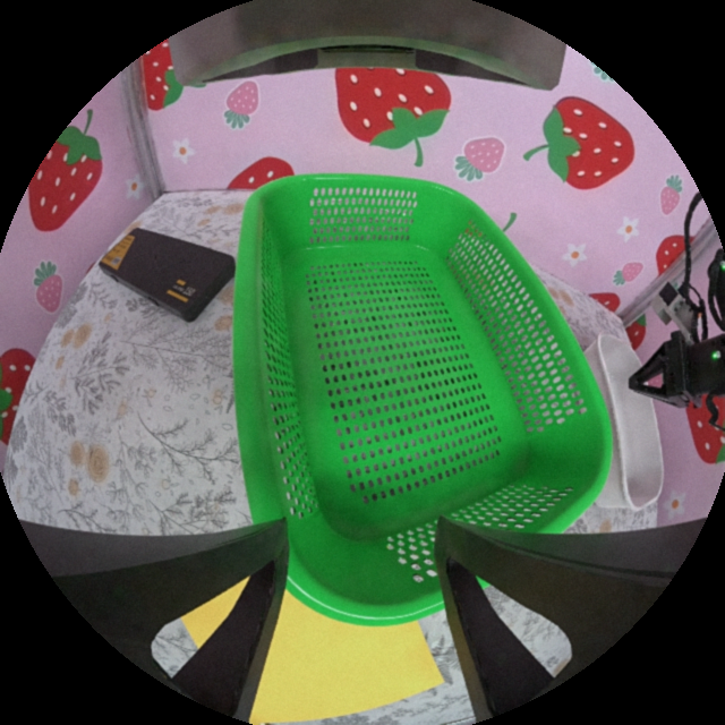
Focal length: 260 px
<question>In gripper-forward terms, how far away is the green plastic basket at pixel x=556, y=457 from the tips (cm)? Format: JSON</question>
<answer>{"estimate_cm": 12}</answer>
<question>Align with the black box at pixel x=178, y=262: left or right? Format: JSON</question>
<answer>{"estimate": "left"}</answer>
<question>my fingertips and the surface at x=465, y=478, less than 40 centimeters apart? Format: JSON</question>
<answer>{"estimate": true}</answer>
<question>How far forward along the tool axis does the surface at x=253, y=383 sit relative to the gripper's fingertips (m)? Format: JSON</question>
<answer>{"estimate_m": 0.05}</answer>
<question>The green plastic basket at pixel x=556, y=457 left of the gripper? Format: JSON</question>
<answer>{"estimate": false}</answer>
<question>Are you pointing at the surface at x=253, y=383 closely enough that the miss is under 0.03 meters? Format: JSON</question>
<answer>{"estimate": false}</answer>
